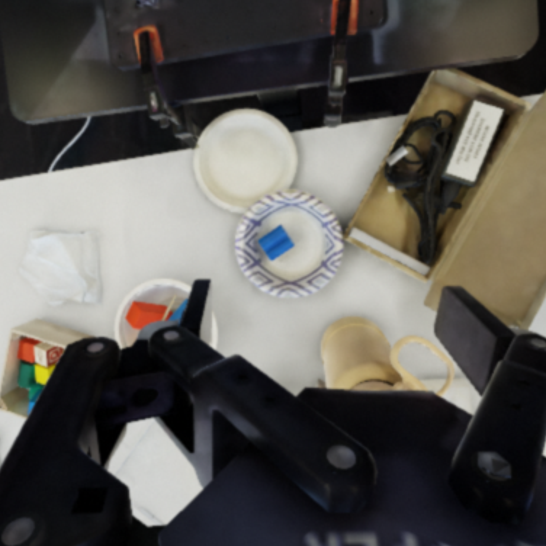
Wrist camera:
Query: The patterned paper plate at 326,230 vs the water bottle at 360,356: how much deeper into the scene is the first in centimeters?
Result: 13.7 centimetres.
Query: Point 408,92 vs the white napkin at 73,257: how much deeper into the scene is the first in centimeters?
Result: 63.0 centimetres.
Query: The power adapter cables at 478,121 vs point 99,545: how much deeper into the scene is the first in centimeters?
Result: 48.1 centimetres.
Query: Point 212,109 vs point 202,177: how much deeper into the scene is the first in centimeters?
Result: 72.7 centimetres.
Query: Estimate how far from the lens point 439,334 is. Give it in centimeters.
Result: 16.3 centimetres.
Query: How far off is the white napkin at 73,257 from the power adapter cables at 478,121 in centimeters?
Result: 61.5 centimetres.
